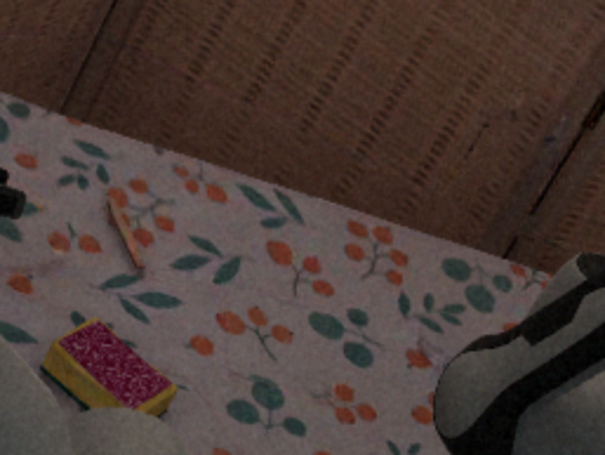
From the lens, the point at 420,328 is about 9 ft away.
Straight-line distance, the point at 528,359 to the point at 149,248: 2 ft.
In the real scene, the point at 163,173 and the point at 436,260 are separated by 1 ft, point to point.
